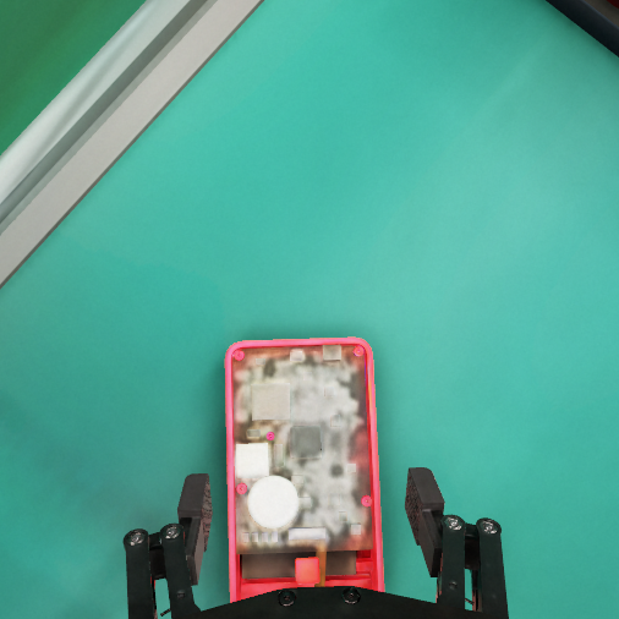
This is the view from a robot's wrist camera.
**Question:** Tell me the distance between the camera and the open terminal @ (277,398). In centimeters, please. Tell me briefly.
**Answer:** It's roughly 21 centimetres from the lens.

**Question:** Which is farther from the spot the photo was taken from, the surface at (461,601) or the surface at (174,438)? Tell me briefly.
**Answer:** That would be the surface at (174,438).

**Question:** So is the surface at (346,125) further from the camera than 54 centimetres, would you say?
**Answer:** No.

**Question:** Check whether the distance from the camera to the surface at (273,250) exceeds 10 centimetres.
**Answer:** Yes.

**Question:** Camera-to-surface at (206,264) range in centimeters? Tell me briefly.
**Answer:** Roughly 23 centimetres.

**Question:** Looking at this photo, what's the depth of the surface at (477,252) in centimeters? Tell me briefly.
**Answer:** Somewhere near 24 centimetres.

**Question:** Calculate the distance from the open terminal @ (277,398) to the surface at (206,264). In centimeters, please. Tell me briefly.
**Answer:** I get 7 centimetres.

